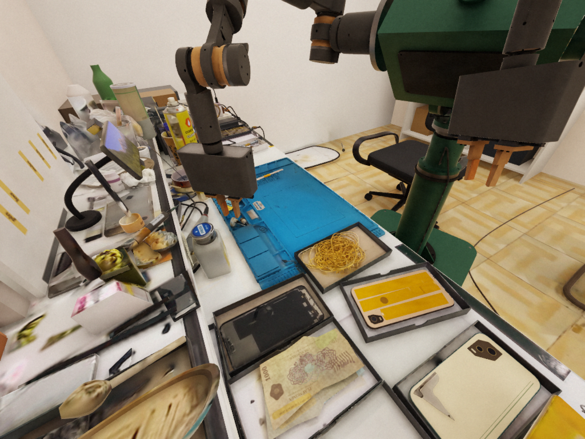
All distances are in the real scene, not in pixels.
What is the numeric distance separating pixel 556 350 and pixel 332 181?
5.339ft

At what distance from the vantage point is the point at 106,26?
1.443m

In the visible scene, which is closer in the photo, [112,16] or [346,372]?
[346,372]

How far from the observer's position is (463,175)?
136.0 centimetres

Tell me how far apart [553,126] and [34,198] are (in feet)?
2.459

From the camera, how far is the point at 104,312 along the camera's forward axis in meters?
0.264

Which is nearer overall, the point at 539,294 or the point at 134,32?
the point at 539,294

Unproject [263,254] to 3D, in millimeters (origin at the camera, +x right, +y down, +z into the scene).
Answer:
(-58, 71, 472)

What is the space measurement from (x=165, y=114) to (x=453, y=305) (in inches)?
31.32

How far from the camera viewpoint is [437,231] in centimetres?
119.9

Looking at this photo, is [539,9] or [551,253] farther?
[551,253]

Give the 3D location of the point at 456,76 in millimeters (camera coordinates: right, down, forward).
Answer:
(364, -318, 517)

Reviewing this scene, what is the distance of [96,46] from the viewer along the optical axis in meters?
1.469

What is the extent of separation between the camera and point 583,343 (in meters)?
1.001

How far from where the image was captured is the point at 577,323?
3.495 ft

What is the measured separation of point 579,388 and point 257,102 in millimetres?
2364

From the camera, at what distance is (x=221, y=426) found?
8.05 inches
